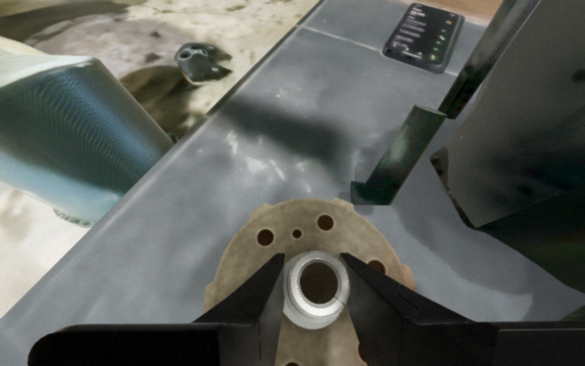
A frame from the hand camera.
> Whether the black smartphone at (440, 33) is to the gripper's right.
Yes.
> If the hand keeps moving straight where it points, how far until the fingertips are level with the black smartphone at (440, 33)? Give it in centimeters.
About 22.0 cm.
